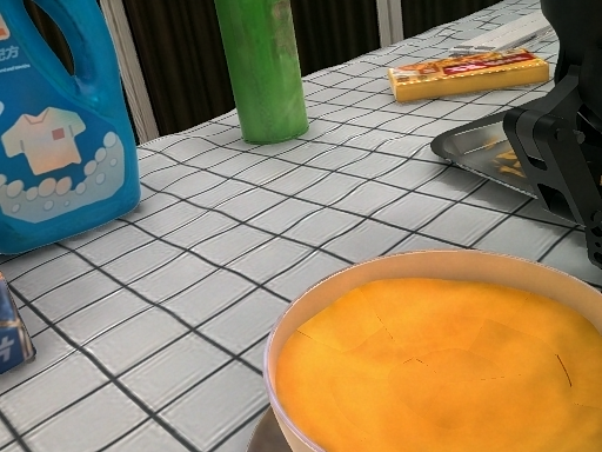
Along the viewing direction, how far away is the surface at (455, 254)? about 241 millimeters
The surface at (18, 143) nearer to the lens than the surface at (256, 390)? no
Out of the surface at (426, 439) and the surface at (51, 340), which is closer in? the surface at (426, 439)
